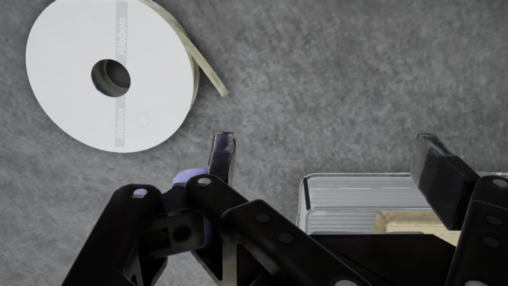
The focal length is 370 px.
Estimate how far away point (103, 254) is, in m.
0.085
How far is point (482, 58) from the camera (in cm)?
20.0
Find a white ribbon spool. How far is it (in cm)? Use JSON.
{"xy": [61, 68], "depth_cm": 18.4}
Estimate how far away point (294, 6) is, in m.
0.189
